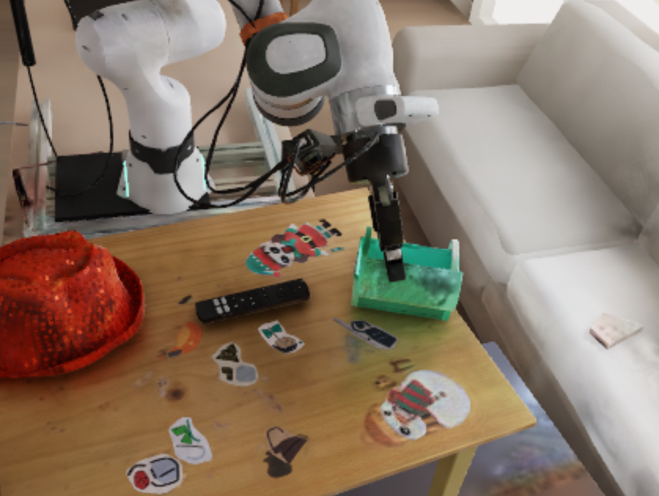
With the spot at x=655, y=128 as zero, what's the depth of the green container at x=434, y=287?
-1.20 m
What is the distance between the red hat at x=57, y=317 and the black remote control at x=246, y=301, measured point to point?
0.24 m
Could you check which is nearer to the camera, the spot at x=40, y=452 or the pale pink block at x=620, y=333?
the spot at x=40, y=452
